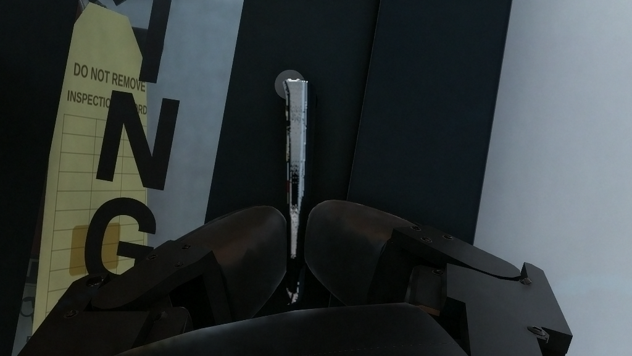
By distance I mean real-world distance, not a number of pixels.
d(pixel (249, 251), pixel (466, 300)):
0.057 m
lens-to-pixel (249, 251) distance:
0.148 m
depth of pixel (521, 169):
0.218 m
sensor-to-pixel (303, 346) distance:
0.079 m
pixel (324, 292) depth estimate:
0.184 m
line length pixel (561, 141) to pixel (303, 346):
0.165 m
